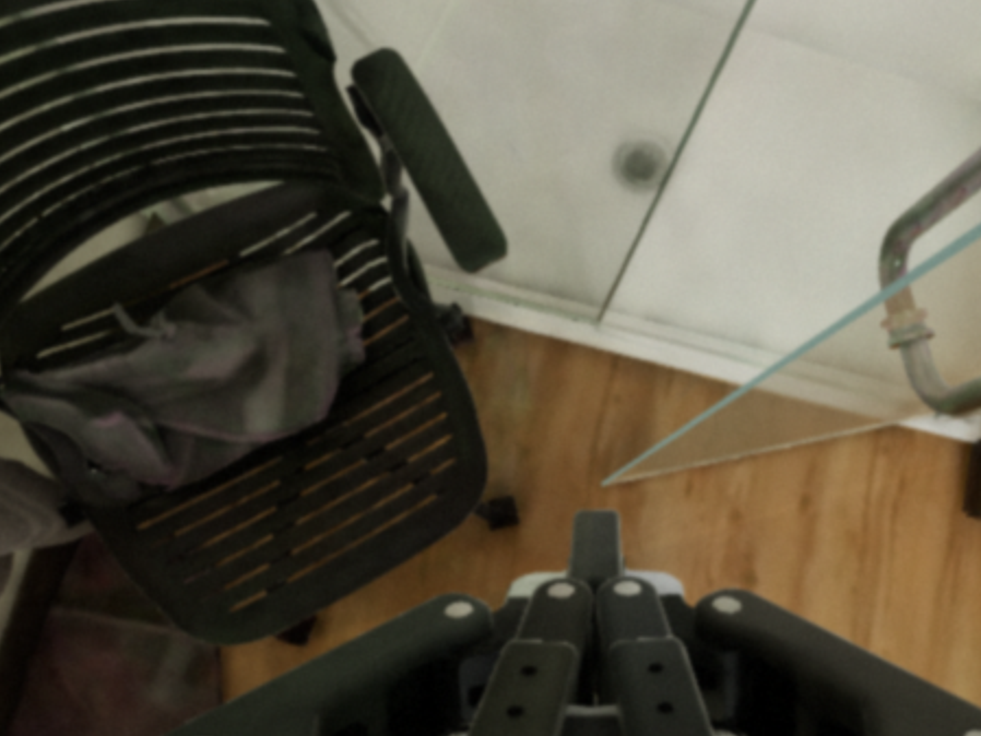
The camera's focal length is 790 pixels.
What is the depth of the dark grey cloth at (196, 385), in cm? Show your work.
Physical span ≈ 19.1 cm
Edge pixels: (160, 310), (233, 460)
Span in the image = √((233 - 160)² + (460 - 310)²) = 167 px
Distance = focal length · physical span / span in the image = 790 · 19.1 / 167 = 90.4 cm
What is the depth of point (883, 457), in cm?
154.1
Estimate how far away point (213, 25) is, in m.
0.651
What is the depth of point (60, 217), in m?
0.762
